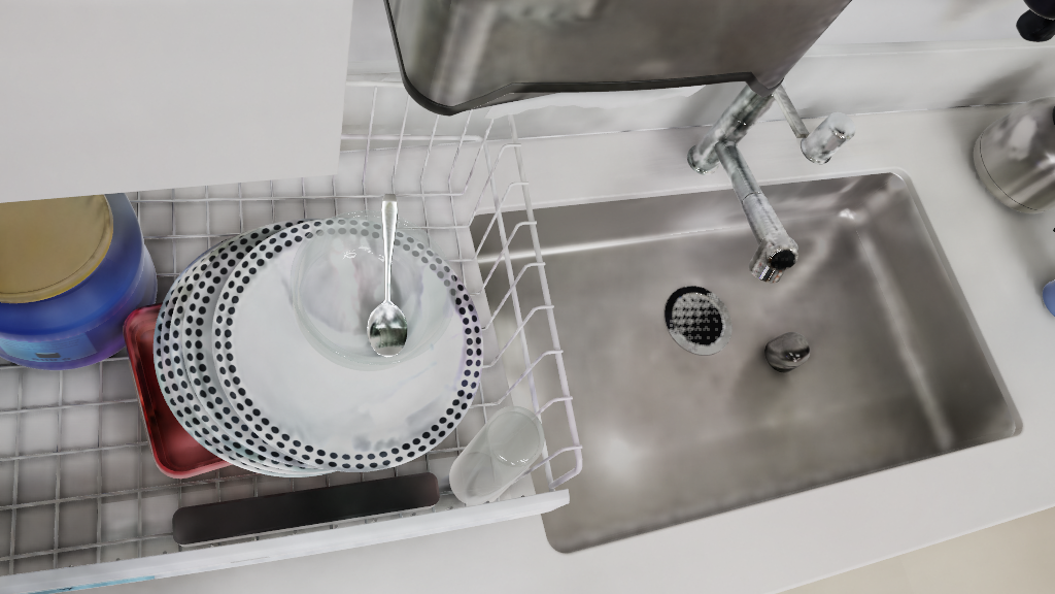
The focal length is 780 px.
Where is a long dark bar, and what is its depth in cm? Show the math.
Pixel: (262, 517)
Edge pixels: (172, 529), (438, 490)
Size in the image = sqrt((438 - 172)**2 + (529 - 490)**2) = 269 px
Physical size ~ 24.9 cm
Depth = focal length * physical size / size in the image = 780 * 24.9 / 269 = 72.2 cm
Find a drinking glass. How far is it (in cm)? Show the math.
Pixel: (482, 461)
Edge pixels: (476, 435), (517, 477)
Size in the image = sqrt((517 - 476)**2 + (477 - 435)**2) = 59 px
Physical size ~ 5.4 cm
Depth = focal length * physical size / size in the image = 780 * 5.4 / 59 = 71.4 cm
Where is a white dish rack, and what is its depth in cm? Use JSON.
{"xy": [275, 549], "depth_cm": 64.2}
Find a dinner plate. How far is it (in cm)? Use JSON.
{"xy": [168, 367], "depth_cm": 71.4}
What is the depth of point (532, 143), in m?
1.030
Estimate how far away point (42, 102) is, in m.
0.305
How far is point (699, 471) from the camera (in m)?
1.068
